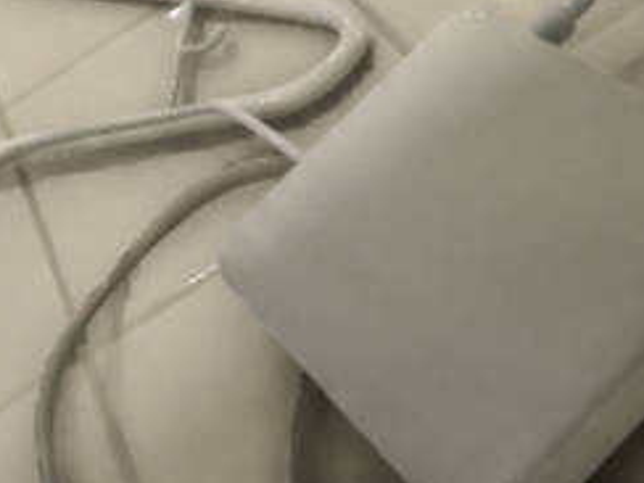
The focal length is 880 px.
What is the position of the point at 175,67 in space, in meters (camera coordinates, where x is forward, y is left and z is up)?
(0.252, 0.043, 0.050)

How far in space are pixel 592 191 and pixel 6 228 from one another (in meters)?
0.168

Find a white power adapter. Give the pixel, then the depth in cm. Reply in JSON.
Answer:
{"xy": [497, 312], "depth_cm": 15.1}

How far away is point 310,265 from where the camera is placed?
0.169m

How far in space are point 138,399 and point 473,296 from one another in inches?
3.47

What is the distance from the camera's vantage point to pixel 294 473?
6.85 inches

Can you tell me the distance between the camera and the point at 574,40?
22.0 centimetres

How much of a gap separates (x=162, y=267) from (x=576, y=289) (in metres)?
0.111

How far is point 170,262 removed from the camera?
0.727 feet

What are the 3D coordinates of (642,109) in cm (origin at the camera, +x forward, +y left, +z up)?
(16.0, -5.7, 2.4)

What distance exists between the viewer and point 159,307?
0.215 metres

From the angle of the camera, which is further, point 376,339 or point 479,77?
point 479,77

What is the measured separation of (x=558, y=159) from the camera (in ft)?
0.529

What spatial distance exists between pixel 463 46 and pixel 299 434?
8.7cm

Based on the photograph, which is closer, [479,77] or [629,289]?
[629,289]

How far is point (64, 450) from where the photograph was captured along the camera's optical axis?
7.89 inches

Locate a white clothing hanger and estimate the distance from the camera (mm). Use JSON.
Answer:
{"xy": [341, 62], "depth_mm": 230}

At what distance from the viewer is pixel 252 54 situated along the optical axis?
25.6cm
